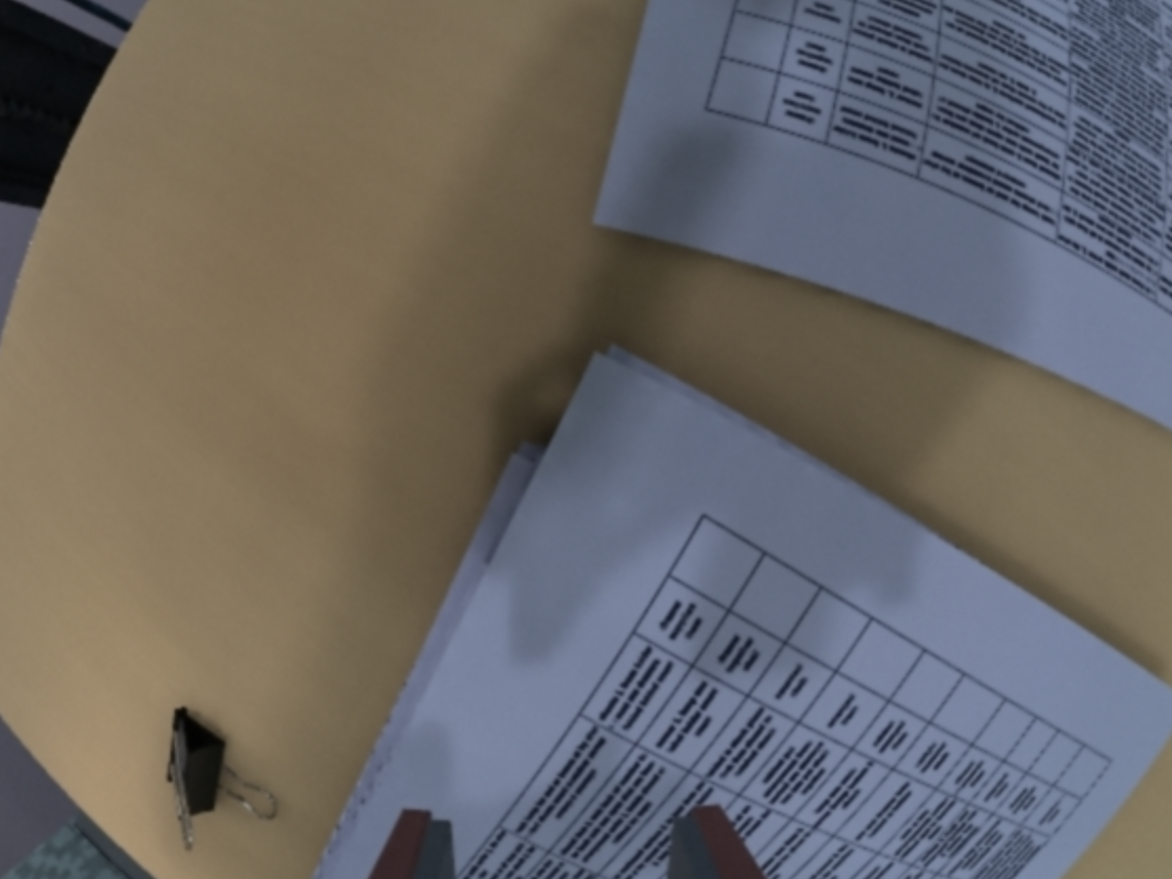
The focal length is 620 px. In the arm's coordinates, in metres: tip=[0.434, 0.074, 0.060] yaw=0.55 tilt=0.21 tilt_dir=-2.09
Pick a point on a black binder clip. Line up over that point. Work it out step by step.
Black binder clip: pixel (203, 772)
Where the gripper would land: (599, 693)
Gap right in the image ≈ -0.136 m
Gap up in the image ≈ -0.065 m
Image right, in the arm's axes = (cos(yaw), sin(yaw)) = (cos(0.55), sin(0.55)) = (0.853, 0.523)
Image up, in the arm's axes = (-sin(yaw), cos(yaw)) = (-0.523, 0.853)
Move = gap right · image right + gap up · image up = -0.136 · (0.853, 0.523) + (-0.065) · (-0.523, 0.853) = (-0.082, -0.127) m
Target = tip + move = (0.434, 0.074) + (-0.082, -0.127) = (0.352, -0.053) m
Distance to move = √((-0.082)² + (-0.127)²) = 0.151 m
Lined up to begin with (within 0.02 m)? 0.151 ≥ 0.02, so no
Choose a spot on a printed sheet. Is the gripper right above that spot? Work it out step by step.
Printed sheet: pixel (939, 3)
Where the gripper would land: (599, 693)
Gap right in the image ≈ 0.092 m
Gap up in the image ≈ 0.177 m
Image right, in the arm's axes = (cos(yaw), sin(yaw)) = (cos(0.55), sin(0.55)) = (0.853, 0.523)
Image up, in the arm's axes = (-sin(yaw), cos(yaw)) = (-0.523, 0.853)
Move = gap right · image right + gap up · image up = 0.092 · (0.853, 0.523) + 0.177 · (-0.523, 0.853) = (-0.014, 0.199) m
Target = tip + move = (0.434, 0.074) + (-0.014, 0.199) = (0.420, 0.273) m
Distance to move = √((-0.014)² + 0.199²) = 0.199 m
Lined up (within 0.02 m)? 0.199 ≥ 0.02, so no
